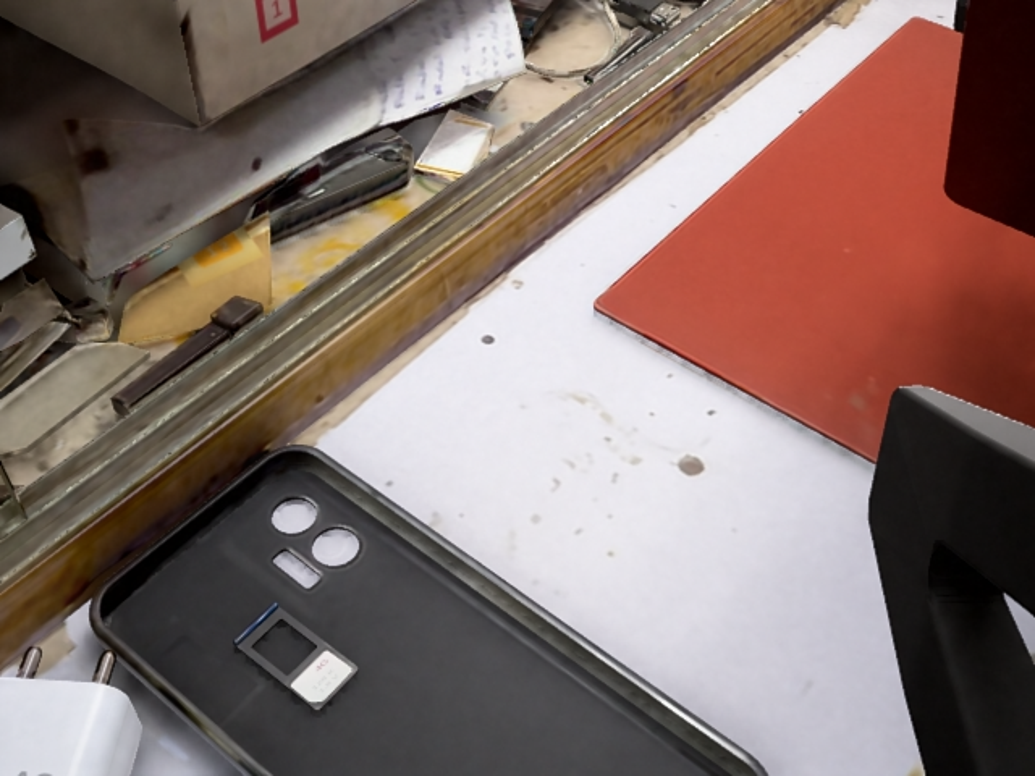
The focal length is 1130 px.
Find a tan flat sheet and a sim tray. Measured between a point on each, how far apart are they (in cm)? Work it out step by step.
Tan flat sheet: at (240, 264), depth ≈ 37.0 cm
Sim tray: at (333, 666), depth ≈ 29.7 cm
Gap across the image ≈ 12.2 cm
Depth gap = 37.0 - 29.7 = 7.3 cm
Distance = sqrt(gap across the image^2 + depth gap^2) = sqrt(12.2^2 + 7.3^2) = 14.2 cm
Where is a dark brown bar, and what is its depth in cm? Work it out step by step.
Location: (167, 369)
Edges: (111, 404), (256, 301)
Size in pixels = sqrt((256 - 111)^2 + (404 - 301)^2) = 178 px
Actual size ≈ 5.4 cm
Depth = focal length * actual size / size in pixels = 1130 * 5.4 / 178 = 34.3 cm
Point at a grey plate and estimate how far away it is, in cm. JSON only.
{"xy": [88, 379], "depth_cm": 34.0}
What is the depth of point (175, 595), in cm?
31.3
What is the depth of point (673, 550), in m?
0.331
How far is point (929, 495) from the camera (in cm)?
8.7
